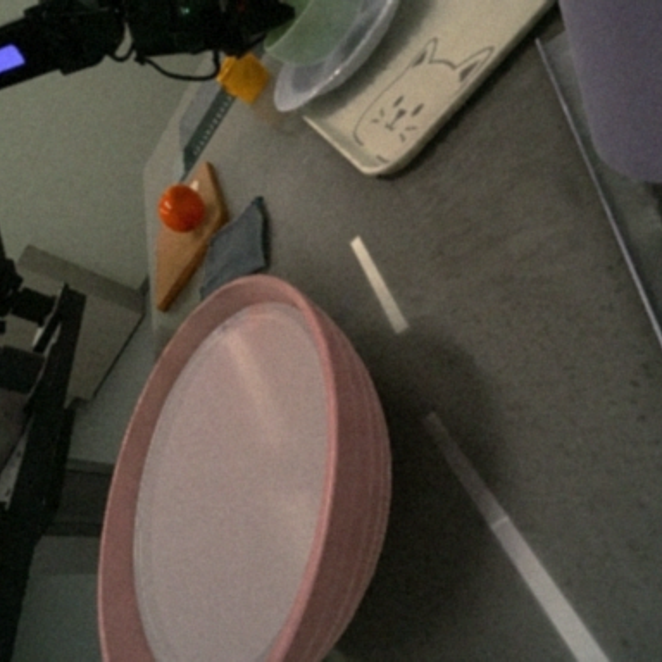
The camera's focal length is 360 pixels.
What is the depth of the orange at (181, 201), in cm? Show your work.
Physical size ≈ 7.3 cm
Opposite edges: (181, 184), (181, 232)
Apparent size = 232 - 184 = 48 px
Depth = focal length * physical size / apparent size = 360 * 7.3 / 48 = 54.8 cm
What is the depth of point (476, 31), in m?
0.286
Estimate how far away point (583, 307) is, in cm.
16.7
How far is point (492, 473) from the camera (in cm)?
17.0
